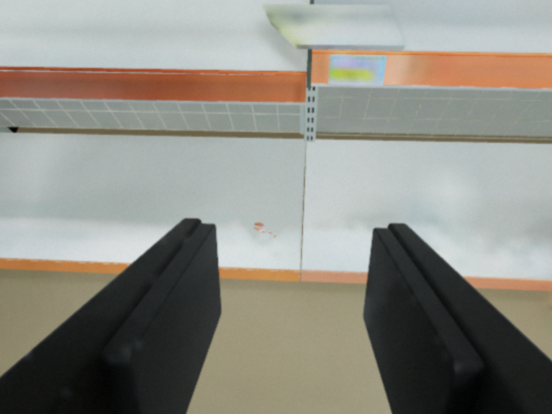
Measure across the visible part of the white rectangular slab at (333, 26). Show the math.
Actual span: about 12.3 cm
Edge pixels: (273, 26), (397, 26)
Span in the image = 397 - 273 = 124 px
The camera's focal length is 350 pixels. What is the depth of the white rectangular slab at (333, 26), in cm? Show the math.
Depth = focal length * actual span / span in the image = 350 * 12.3 / 124 = 34.7 cm
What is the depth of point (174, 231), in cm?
6.5
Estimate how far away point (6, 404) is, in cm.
2.8
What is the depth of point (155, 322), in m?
0.042
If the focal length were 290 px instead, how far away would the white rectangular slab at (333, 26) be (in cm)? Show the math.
Depth = focal length * actual span / span in the image = 290 * 12.3 / 124 = 28.8 cm
